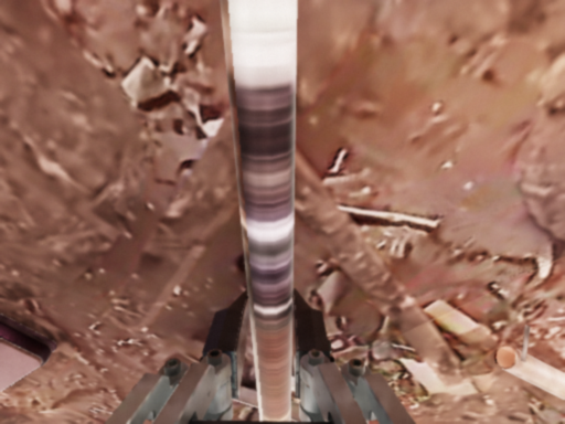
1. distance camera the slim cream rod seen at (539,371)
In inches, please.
10.2 inches
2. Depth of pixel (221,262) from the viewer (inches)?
8.9 inches
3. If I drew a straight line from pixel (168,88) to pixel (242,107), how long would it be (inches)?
2.8 inches
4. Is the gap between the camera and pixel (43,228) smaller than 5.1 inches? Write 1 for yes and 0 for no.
0
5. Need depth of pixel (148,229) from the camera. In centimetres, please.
21.1 centimetres
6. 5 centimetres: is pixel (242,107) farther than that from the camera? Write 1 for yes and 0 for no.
1
